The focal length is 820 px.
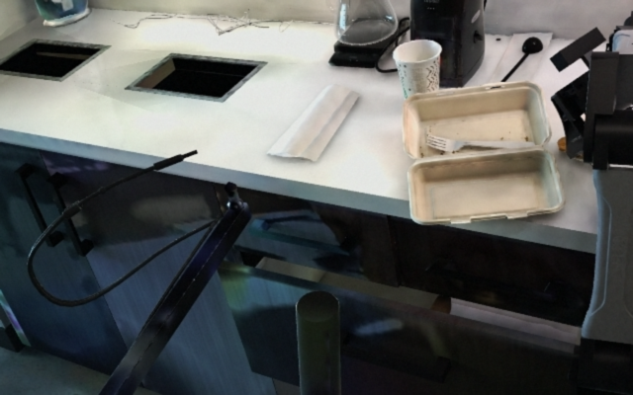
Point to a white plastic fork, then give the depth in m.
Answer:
[448, 146], 1.407 m

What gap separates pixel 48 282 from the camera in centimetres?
215.5

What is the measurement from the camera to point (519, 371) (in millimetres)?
1368

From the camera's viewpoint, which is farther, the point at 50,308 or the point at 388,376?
the point at 50,308

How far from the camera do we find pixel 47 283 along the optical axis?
7.090 ft

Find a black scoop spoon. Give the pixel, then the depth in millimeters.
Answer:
[528,43], 1642 millimeters

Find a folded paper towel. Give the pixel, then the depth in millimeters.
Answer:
[330, 105], 1585 millimeters

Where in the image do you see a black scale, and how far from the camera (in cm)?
(358, 56), 173.9 cm

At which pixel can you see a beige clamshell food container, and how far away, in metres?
(441, 197), 1.305 metres

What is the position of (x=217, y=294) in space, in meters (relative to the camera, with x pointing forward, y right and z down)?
(1.793, -0.217, 0.213)

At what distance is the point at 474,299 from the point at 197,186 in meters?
0.572

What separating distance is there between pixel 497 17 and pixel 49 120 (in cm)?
98.3

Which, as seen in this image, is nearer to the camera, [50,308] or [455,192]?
[455,192]

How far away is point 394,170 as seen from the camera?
1404 mm

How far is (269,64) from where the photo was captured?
1.821m

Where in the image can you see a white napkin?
(504, 66)

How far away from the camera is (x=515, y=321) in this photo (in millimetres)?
1484

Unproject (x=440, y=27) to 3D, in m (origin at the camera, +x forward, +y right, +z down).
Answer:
(1.522, 0.230, -0.316)

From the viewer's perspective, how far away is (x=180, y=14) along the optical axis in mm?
2156

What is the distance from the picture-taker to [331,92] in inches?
63.62

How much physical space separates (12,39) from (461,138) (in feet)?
4.524

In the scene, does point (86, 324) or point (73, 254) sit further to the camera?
point (86, 324)

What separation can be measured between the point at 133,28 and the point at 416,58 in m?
0.907
